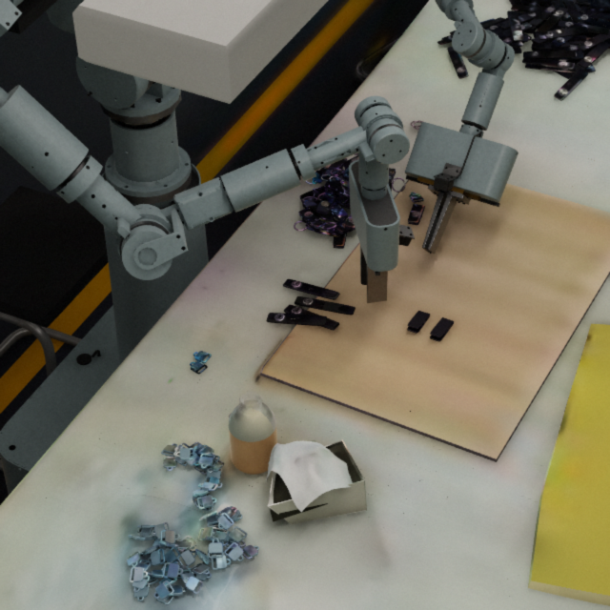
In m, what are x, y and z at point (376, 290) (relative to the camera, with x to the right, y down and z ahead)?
(0.104, -0.022, 2.414)

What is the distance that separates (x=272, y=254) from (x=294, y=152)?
0.440 meters

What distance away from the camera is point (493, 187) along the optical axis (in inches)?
97.98

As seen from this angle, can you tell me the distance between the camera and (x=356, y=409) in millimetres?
2353

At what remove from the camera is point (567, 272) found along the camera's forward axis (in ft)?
8.387

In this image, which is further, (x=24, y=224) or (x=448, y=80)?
(x=24, y=224)

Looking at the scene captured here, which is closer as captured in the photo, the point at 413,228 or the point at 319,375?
the point at 319,375

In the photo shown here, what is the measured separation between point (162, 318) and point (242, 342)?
136mm

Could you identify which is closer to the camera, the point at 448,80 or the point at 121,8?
the point at 121,8

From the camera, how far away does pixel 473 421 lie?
7.632ft

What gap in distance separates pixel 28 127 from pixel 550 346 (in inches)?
33.45

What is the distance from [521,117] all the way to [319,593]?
1086mm

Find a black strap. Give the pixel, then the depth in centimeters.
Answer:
(321,290), 253.7 centimeters

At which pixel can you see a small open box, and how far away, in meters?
(322, 488), 2.152 meters

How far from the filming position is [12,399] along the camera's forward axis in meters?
3.461

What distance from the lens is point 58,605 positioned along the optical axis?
2116 millimetres

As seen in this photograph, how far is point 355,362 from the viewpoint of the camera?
2421 mm

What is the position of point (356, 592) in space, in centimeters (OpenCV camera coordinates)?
(6.7, 37.0, 211.9)

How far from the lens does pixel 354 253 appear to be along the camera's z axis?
102.50 inches
